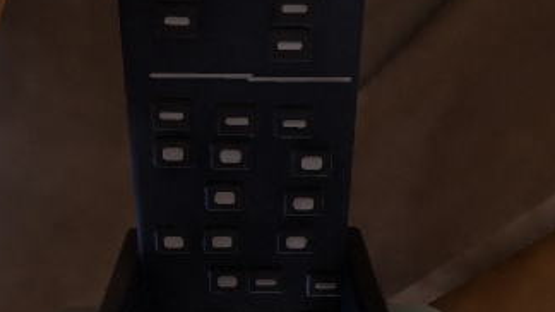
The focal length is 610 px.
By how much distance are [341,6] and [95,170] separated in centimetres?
31.0

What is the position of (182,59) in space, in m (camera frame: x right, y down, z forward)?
(-0.018, -0.019, 0.116)

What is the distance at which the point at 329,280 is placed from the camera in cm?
13.7

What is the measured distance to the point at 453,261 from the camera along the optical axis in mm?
178

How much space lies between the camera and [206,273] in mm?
137

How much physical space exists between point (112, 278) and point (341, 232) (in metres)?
0.050

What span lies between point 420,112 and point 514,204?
82 millimetres

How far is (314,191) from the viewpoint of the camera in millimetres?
128

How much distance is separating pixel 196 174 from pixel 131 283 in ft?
0.089

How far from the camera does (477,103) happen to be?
0.207 m

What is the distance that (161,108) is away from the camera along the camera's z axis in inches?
4.68

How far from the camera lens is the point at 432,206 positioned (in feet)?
0.656

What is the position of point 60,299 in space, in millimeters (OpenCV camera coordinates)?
(-182, 120, 513)

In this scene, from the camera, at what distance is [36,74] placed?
1.127 ft
